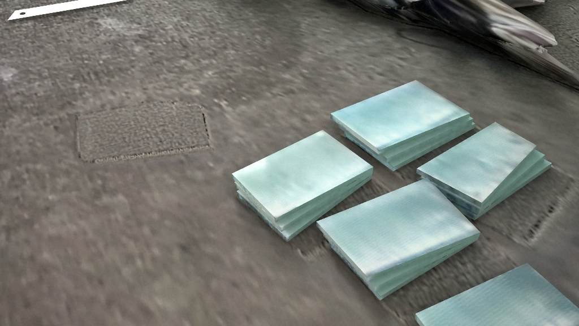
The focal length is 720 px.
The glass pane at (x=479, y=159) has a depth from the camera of 43.2 centimetres.
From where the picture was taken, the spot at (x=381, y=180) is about 43.5 centimetres away.
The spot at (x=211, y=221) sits 40.8 centimetres from the camera.
